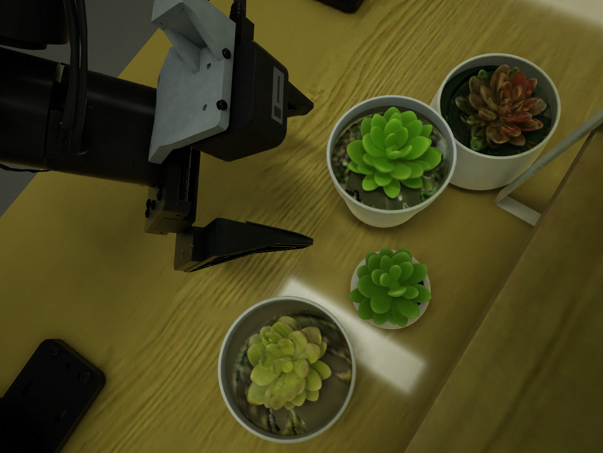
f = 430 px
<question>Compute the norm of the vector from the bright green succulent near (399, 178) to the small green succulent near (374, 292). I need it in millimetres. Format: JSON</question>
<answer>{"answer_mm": 90}</answer>
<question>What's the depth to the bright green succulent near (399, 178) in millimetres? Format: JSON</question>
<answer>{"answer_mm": 282}</answer>
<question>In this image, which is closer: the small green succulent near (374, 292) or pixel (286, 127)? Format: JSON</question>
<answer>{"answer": "pixel (286, 127)"}</answer>
